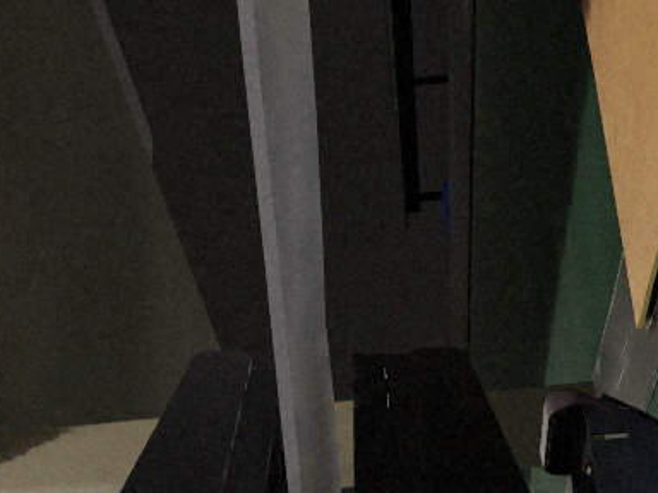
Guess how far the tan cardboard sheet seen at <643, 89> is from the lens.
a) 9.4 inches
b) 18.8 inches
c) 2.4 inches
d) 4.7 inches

b

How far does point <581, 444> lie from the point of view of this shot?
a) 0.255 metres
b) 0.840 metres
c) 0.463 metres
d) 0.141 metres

c

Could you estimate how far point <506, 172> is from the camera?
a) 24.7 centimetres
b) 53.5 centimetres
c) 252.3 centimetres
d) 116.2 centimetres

d

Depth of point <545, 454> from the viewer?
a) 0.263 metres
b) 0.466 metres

b

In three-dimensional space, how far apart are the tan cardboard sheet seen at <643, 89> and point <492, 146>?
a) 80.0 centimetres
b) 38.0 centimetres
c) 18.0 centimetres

a

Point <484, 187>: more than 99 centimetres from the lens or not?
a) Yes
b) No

a

